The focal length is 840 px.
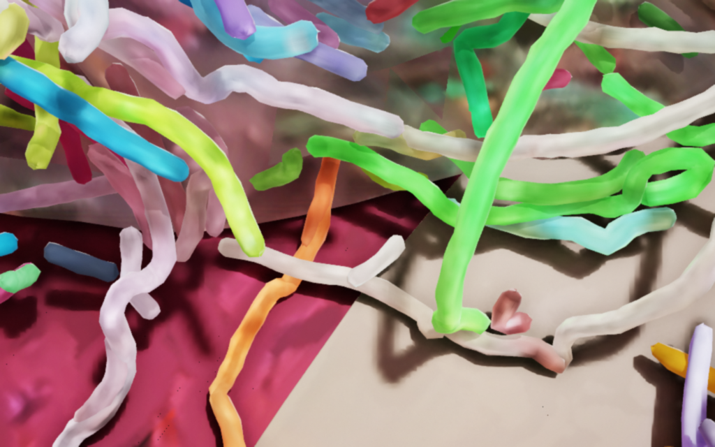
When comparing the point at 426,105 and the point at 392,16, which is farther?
the point at 426,105

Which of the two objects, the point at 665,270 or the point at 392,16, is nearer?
the point at 392,16

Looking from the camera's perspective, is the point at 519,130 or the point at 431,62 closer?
the point at 519,130

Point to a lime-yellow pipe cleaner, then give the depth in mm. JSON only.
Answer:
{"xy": [239, 201], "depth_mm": 157}

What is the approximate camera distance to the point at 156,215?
173mm

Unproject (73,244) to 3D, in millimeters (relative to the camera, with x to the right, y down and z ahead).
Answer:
(-75, 5, 222)

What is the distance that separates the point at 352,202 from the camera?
0.722ft

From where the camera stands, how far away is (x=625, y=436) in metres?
0.203

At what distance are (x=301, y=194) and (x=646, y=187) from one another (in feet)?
0.276

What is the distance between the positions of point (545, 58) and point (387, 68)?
4.8 centimetres

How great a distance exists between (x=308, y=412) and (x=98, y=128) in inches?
3.59

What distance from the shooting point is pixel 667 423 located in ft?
0.669

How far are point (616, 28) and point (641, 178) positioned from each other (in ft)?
0.114

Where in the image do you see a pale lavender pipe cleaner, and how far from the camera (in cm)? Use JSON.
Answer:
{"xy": [159, 230], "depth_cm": 17.4}

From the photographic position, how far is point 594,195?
19.5cm

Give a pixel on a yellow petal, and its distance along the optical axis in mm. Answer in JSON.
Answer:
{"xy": [662, 350], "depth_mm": 197}

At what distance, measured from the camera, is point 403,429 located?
0.205 m

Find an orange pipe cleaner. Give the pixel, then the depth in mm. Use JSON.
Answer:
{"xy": [255, 314], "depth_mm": 211}

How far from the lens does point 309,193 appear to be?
0.216 m

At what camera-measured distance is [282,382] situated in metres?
0.212

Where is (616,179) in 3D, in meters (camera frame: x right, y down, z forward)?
(0.061, -0.010, 0.197)
